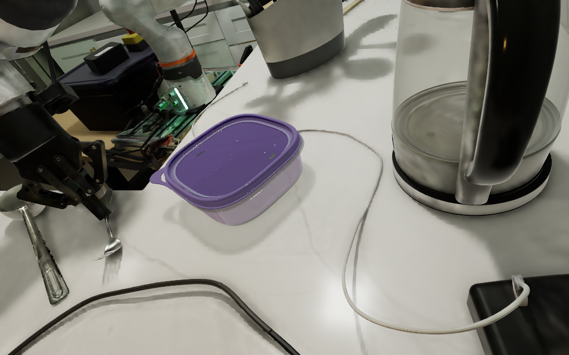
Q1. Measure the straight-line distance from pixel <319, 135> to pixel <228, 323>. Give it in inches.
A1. 11.7 in

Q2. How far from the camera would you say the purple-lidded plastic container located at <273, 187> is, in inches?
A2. 15.6 in

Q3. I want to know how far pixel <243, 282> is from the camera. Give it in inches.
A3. 13.5 in

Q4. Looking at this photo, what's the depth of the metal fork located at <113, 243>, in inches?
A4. 17.3 in

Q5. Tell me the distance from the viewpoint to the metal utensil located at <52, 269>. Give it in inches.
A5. 16.9 in

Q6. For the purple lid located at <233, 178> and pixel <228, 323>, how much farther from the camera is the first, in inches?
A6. 2.9 in

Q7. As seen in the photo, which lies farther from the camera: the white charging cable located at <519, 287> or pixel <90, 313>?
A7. pixel <90, 313>

